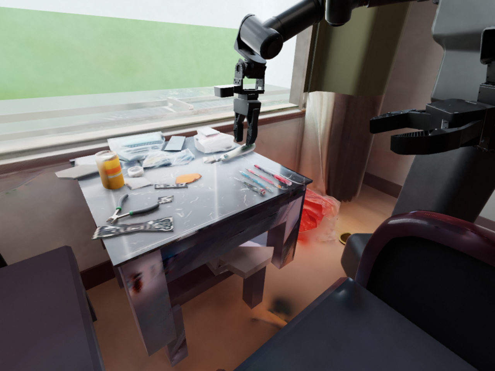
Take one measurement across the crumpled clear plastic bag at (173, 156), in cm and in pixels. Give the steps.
Real span ≈ 16.6 cm
Opposite edges: (143, 161), (193, 154)
Span in the image = sqrt((193 - 143)^2 + (161 - 154)^2) = 50 px
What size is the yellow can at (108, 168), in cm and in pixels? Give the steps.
Real span ≈ 10.5 cm
Opposite edges: (104, 150), (114, 189)
Span in the image = sqrt((114 - 104)^2 + (189 - 150)^2) = 40 px
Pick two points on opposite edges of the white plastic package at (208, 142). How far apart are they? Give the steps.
Real span ≈ 14.7 cm
Opposite edges: (194, 143), (233, 142)
Span in the image = sqrt((233 - 194)^2 + (143 - 142)^2) = 39 px
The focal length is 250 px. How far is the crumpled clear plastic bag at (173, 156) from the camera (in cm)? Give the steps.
Depth = focal length * real span / span in the image = 250 * 16.6 / 50 = 83.0 cm
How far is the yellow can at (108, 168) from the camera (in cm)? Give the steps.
Depth = focal length * real span / span in the image = 250 * 10.5 / 40 = 65.6 cm
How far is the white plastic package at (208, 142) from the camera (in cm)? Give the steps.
Depth = focal length * real span / span in the image = 250 * 14.7 / 39 = 94.2 cm
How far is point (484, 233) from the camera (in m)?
0.460
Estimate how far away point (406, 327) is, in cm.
57.6
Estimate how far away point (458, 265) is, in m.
0.495
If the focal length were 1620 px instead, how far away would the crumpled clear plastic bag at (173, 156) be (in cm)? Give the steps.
Depth = focal length * real span / span in the image = 1620 * 16.6 / 50 = 537.8 cm
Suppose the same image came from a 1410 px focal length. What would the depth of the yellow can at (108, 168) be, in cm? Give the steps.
Depth = focal length * real span / span in the image = 1410 * 10.5 / 40 = 370.1 cm
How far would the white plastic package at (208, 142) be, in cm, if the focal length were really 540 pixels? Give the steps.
Depth = focal length * real span / span in the image = 540 * 14.7 / 39 = 203.5 cm
